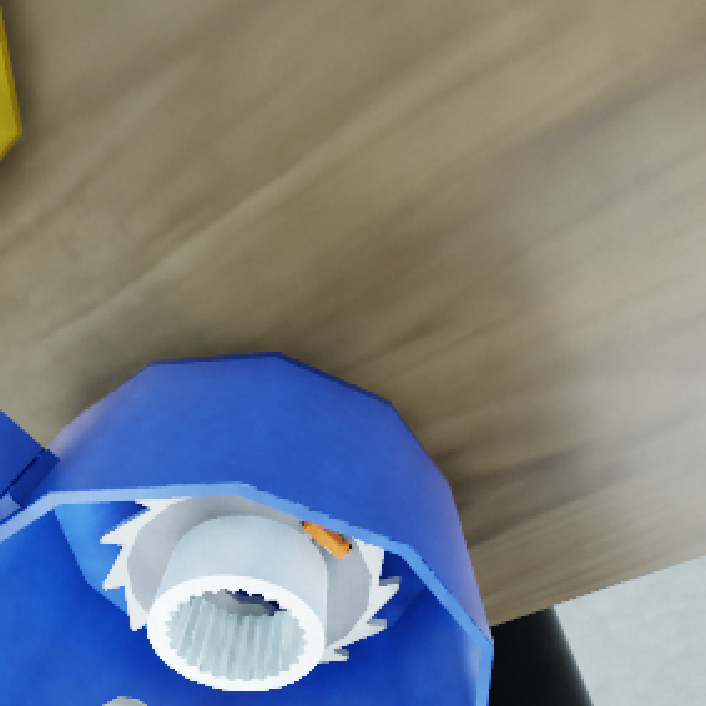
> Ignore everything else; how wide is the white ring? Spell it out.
sixty-four millimetres
